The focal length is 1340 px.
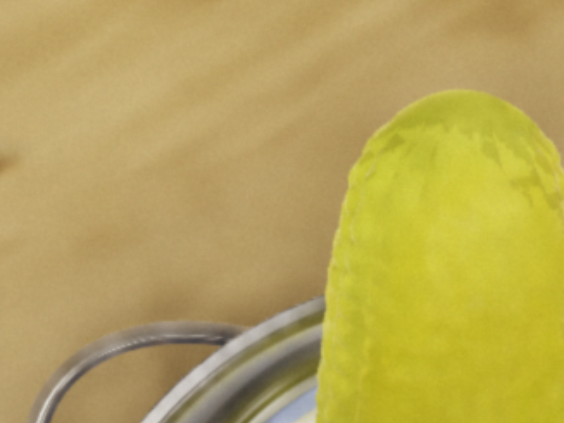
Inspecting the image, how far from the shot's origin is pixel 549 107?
265 mm

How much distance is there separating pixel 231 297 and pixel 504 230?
0.107m

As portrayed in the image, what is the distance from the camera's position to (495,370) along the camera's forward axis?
0.556ft

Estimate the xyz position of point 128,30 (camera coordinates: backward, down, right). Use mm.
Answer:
(-273, -37, -31)

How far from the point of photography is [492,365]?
0.555 ft

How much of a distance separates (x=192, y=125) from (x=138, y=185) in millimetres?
16

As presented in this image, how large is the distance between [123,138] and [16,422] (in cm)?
5.8

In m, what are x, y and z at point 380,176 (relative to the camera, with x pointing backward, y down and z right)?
(-0.171, -0.004, 0.013)

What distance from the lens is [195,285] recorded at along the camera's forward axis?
10.48 inches

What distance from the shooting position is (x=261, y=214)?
0.267 metres

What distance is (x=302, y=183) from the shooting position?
267 mm

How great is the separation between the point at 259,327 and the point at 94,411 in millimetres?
69

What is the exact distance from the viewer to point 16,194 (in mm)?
271

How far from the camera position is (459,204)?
6.52 inches
